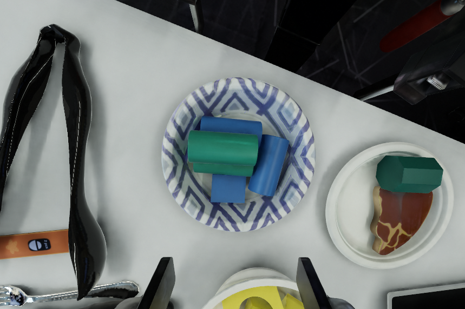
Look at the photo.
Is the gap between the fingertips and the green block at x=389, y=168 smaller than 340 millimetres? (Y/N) Y.
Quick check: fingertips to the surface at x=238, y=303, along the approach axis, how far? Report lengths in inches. In the pointing direction, the distance still to close between the jaws and the surface at x=238, y=303 is 1.5 inches.
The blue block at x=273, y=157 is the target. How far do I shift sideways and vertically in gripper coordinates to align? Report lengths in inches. The sideways and vertical offset from the gripper's axis to the blue block at x=273, y=157 is 1.4 inches to the right and 2.1 inches up.
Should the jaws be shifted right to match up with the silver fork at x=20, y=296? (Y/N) N.
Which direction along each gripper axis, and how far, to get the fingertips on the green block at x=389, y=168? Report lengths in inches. The TCP reaches the green block at x=389, y=168 after a tool-frame translation of 6.5 inches to the right, 1.4 inches up and 3.5 inches forward.
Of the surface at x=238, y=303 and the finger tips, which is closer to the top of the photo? The finger tips are closer to the top edge than the surface at x=238, y=303.
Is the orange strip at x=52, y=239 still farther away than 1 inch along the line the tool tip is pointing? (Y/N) Y.
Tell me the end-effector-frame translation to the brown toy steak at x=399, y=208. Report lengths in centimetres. Using the gripper's own axes, the move from the fingertips to the brown toy steak at x=399, y=208 is 18.8 centimetres to the right, 1.3 centimetres down and 8.9 centimetres forward.
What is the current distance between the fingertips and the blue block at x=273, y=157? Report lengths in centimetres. Measured from the fingertips, the blue block at x=273, y=157 is 9.8 centimetres away.
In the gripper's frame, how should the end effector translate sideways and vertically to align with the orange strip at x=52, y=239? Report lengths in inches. Aligning the claw with the orange strip at x=52, y=239 in gripper coordinates takes 8.1 inches to the left and 1.6 inches down.
